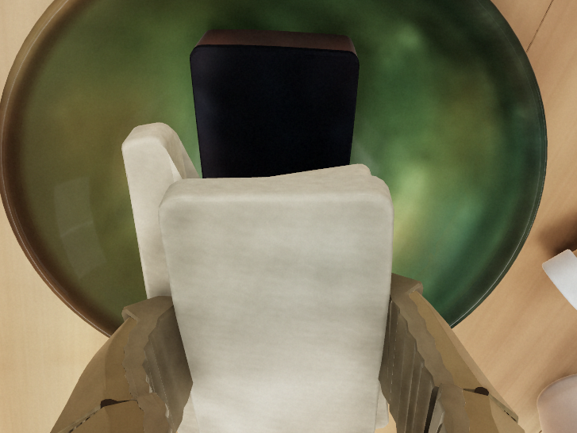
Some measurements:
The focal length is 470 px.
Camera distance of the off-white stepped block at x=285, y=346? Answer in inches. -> It's about 5.1 in away.
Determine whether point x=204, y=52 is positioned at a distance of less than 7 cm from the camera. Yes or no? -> No
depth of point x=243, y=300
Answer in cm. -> 12.0 cm.
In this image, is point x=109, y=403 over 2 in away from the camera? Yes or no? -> Yes
